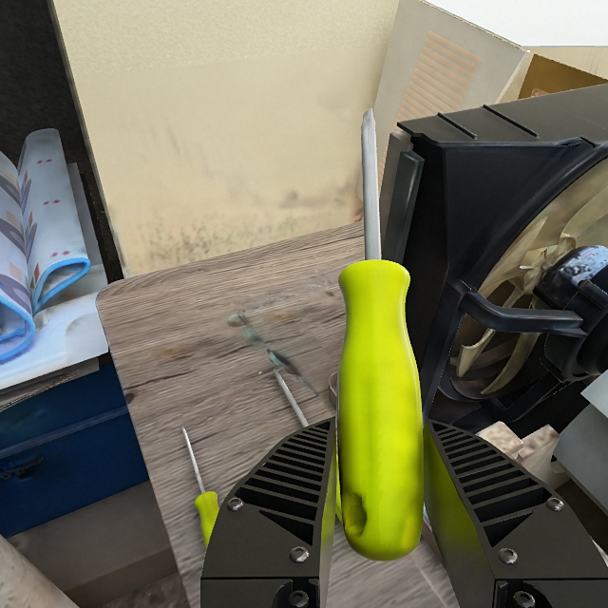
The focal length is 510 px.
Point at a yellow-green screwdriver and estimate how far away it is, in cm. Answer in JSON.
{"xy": [390, 370], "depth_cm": 15.0}
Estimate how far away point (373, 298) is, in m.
0.161
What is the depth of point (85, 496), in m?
0.960
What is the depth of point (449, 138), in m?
0.290
